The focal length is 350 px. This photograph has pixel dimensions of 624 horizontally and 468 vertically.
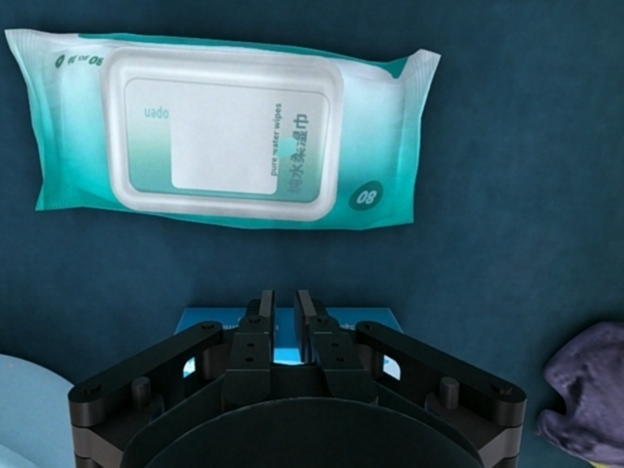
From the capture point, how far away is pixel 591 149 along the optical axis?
0.233 meters

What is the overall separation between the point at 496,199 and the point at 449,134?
53mm

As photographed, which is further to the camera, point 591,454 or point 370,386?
point 591,454

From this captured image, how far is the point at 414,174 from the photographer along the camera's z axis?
0.201 meters

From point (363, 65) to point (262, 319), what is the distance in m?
0.140

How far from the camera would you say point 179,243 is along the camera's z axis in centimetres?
21.7

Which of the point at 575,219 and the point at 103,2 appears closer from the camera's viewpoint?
the point at 103,2

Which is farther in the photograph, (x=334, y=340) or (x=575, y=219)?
(x=575, y=219)

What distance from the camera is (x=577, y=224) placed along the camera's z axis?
9.77 inches

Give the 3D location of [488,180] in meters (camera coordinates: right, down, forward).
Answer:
(0.106, -0.033, 0.230)

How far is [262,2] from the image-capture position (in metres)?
0.182

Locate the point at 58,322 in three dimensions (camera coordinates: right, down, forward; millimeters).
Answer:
(-174, 61, 223)

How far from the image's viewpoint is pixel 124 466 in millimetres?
73

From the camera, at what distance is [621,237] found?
0.837 feet

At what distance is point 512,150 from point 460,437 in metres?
0.189

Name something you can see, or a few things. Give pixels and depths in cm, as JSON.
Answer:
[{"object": "wet wipes pack", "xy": [257, 166], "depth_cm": 15.5}]

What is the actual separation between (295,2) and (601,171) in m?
0.210

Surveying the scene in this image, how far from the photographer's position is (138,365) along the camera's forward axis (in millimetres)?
106
